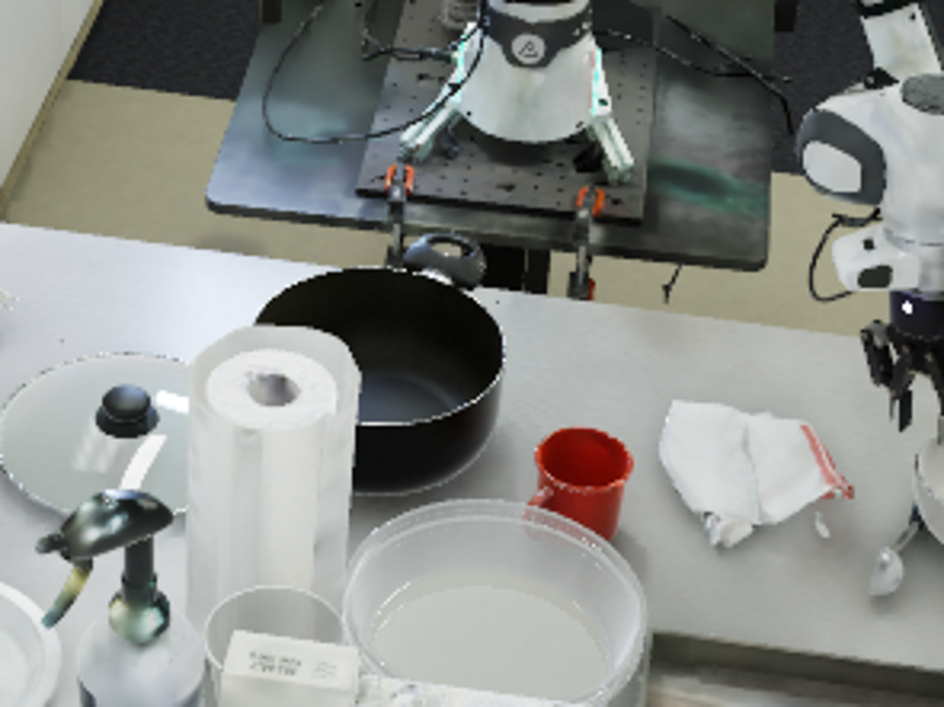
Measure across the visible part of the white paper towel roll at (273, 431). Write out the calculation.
Real size ~ 21.4 cm
Opposite edges: (270, 584), (276, 326)
Size in the image = sqrt((276 - 270)**2 + (584 - 326)**2) = 258 px
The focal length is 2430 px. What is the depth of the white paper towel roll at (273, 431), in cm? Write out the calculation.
Depth = focal length * real size / size in the image = 2430 * 21.4 / 258 = 201.6 cm
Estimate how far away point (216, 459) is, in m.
1.949
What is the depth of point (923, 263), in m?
2.151
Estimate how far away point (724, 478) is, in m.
2.309
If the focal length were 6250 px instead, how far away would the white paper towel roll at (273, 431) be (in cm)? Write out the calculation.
Depth = focal length * real size / size in the image = 6250 * 21.4 / 258 = 518.4 cm
